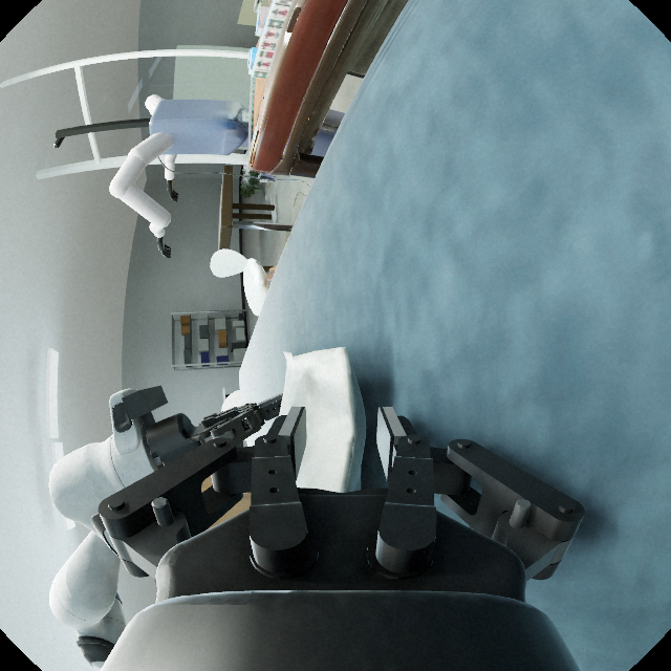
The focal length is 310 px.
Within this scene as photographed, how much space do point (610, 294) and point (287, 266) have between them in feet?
1.140

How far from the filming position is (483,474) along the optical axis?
0.273 ft

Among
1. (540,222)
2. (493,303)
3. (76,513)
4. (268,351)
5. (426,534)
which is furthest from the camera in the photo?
(268,351)

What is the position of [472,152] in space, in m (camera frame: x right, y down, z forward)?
(0.056, -0.075, 0.101)

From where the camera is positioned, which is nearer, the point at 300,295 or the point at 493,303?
the point at 493,303

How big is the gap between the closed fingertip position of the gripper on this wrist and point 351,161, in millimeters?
180

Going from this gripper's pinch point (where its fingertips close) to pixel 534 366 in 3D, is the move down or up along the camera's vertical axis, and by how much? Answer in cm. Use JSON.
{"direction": "up", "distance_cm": 3.6}

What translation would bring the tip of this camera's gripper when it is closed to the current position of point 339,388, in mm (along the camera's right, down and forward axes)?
(-1, -16, 29)

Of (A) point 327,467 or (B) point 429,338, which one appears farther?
(A) point 327,467

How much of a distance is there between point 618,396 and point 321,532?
0.287 feet

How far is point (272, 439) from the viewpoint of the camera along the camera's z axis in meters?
0.107

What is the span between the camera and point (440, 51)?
0.328ft

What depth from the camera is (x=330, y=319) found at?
0.820 feet

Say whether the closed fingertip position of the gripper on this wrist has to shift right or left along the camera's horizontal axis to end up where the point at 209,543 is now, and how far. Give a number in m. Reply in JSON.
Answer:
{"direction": "left", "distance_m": 0.032}

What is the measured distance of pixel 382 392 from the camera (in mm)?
181

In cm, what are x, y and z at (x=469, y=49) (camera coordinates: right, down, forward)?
(6.0, -12.8, 8.5)

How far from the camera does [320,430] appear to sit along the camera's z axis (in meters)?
0.196

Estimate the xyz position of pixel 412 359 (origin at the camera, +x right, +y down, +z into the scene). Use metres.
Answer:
(0.039, 0.012, 0.152)

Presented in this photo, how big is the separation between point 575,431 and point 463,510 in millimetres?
47

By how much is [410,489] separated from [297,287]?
287mm

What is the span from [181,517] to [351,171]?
222mm

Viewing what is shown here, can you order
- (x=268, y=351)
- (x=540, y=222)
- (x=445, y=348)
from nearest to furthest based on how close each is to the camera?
(x=540, y=222) → (x=445, y=348) → (x=268, y=351)

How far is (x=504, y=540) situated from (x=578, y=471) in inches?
1.32

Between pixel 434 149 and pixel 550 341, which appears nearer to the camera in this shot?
pixel 550 341

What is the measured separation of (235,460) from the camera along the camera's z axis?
0.102 meters

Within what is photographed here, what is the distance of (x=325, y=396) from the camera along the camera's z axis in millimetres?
196

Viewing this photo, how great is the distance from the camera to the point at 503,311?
0.099 m
